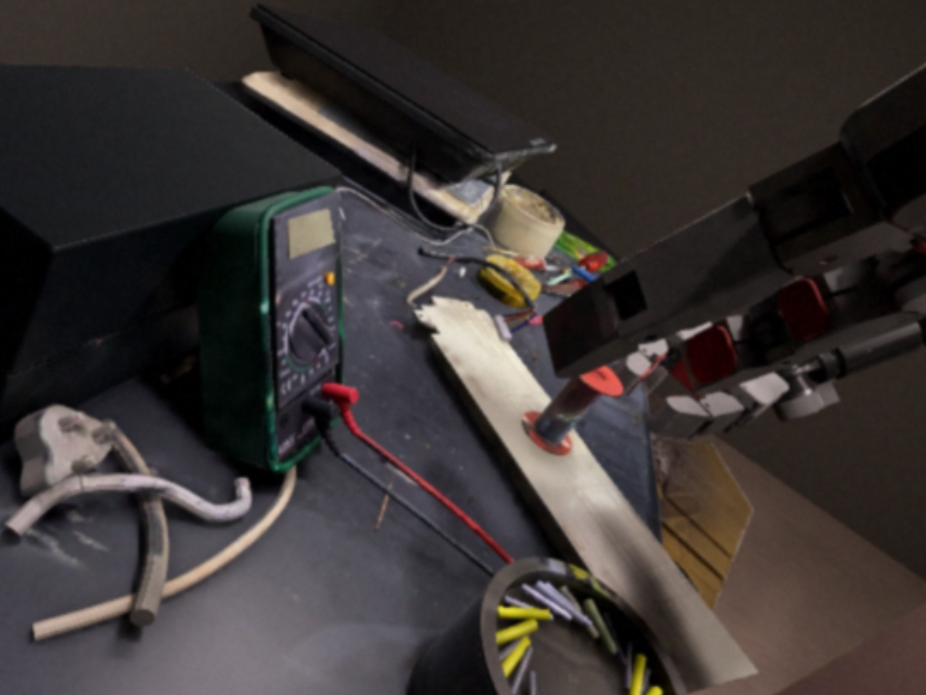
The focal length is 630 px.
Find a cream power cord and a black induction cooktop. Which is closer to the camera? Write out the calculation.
Cream power cord: pixel (259, 526), depth ≈ 32.4 cm
Black induction cooktop: pixel (416, 118), depth ≈ 69.3 cm
Compare the depths: 32.4 < 69.3
Closer: cream power cord
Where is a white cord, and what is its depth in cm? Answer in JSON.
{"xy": [26, 519], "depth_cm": 27.0}
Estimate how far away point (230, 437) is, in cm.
34.5
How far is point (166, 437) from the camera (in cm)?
35.1
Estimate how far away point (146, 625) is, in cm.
25.7
